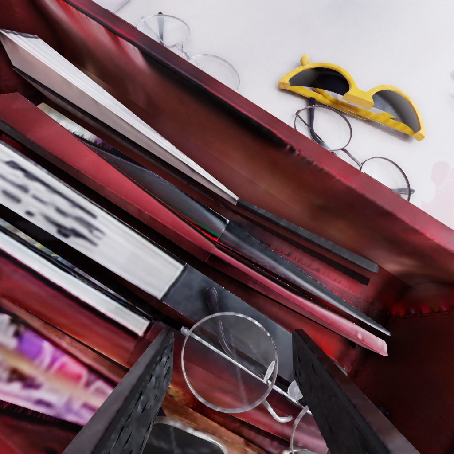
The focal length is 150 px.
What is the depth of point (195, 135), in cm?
12.7
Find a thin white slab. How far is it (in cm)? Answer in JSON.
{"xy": [78, 87], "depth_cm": 10.5}
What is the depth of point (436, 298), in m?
0.104
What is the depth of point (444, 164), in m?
0.146
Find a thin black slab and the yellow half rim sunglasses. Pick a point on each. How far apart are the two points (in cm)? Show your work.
Thin black slab: pixel (170, 192), depth ≈ 11.7 cm
Yellow half rim sunglasses: pixel (307, 74), depth ≈ 14.4 cm
Difference in the image plane ≈ 17.0 cm
Depth difference = 14.4 − 11.7 = 2.7 cm
Distance = √(difference in the image plane² + depth difference²) = √(17.0² + 2.7²) = 17.2 cm
